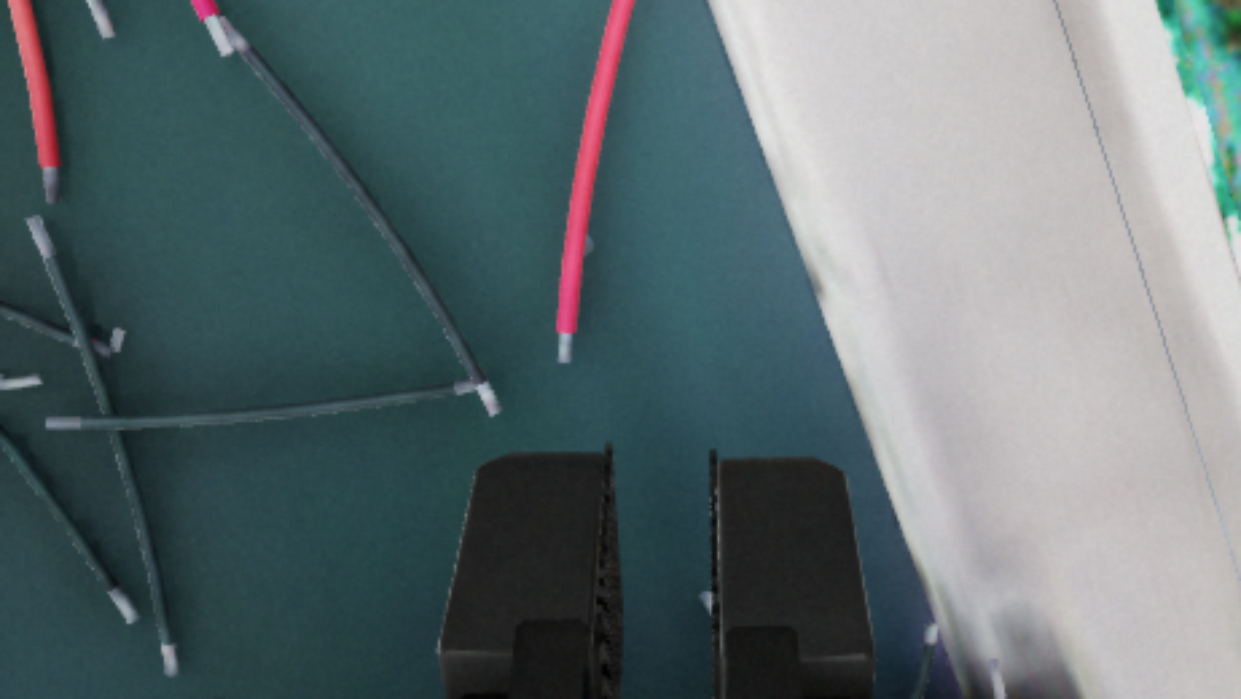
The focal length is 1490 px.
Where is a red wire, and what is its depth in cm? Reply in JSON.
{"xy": [573, 270], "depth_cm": 16.5}
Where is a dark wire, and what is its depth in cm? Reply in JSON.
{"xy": [119, 442], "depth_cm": 16.4}
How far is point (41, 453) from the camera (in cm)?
16.8
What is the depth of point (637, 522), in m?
0.17
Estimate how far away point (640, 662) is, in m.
0.17
